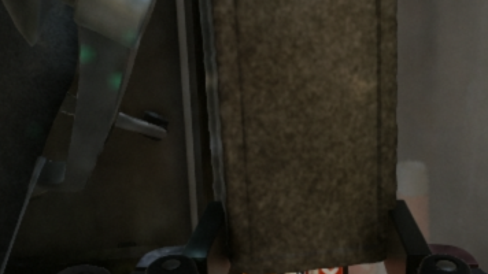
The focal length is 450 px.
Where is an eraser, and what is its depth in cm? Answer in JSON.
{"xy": [299, 188], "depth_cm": 13.8}
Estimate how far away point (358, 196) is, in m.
0.142
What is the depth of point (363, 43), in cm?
13.3
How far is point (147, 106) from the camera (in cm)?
105.9
